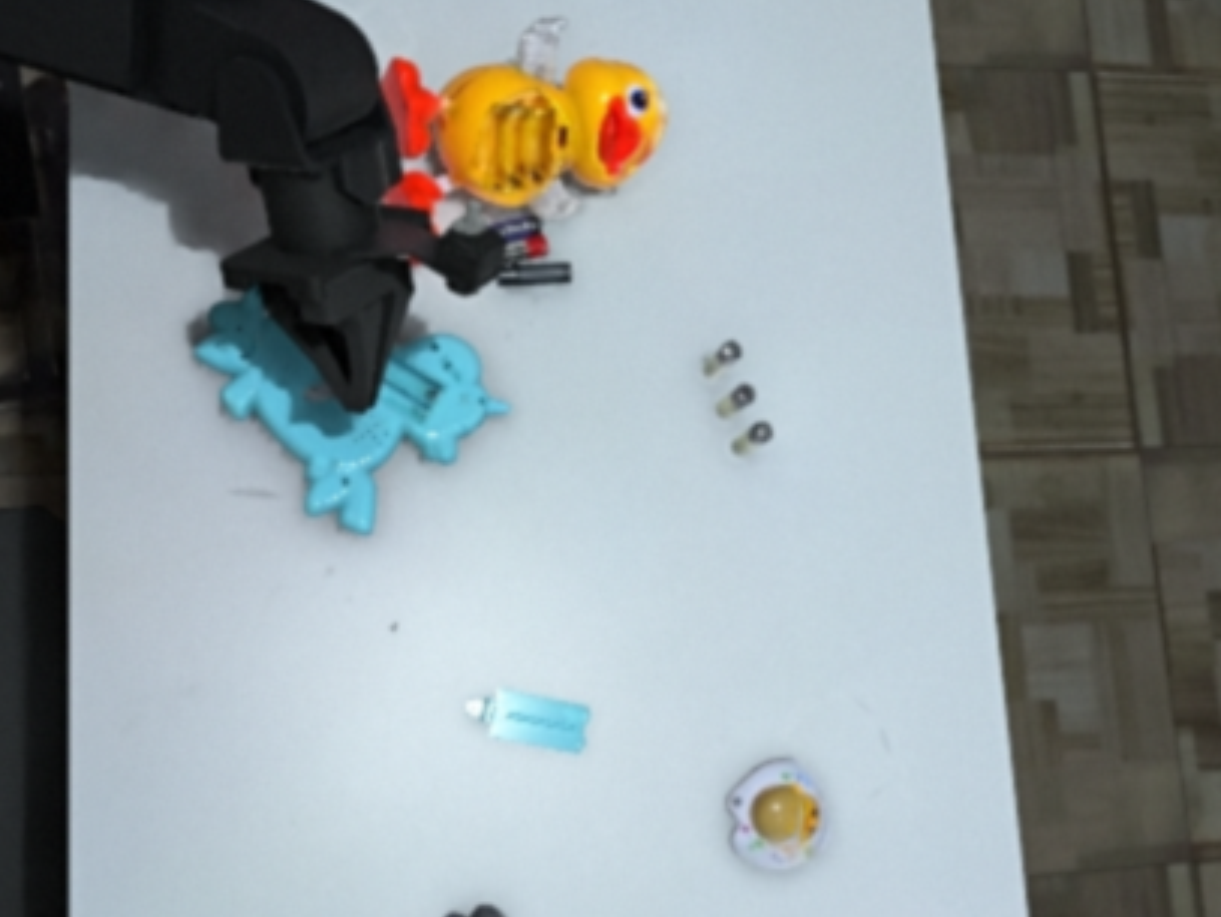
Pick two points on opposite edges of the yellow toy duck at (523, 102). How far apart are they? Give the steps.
Physical size ≈ 10.2 cm
Edges: (520, 36), (528, 203)
Size in the image = √((528 − 520)² + (203 − 36)²) = 167 px
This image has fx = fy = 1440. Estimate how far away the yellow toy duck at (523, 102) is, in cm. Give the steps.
Depth = focal length × physical size ÷ size in the image = 1440 × 10.2 ÷ 167 = 88.0 cm
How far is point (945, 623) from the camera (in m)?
0.975
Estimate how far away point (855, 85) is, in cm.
103.4
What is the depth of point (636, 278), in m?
0.972
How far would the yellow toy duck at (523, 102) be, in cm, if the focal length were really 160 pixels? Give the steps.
Depth = focal length × physical size ÷ size in the image = 160 × 10.2 ÷ 167 = 9.8 cm
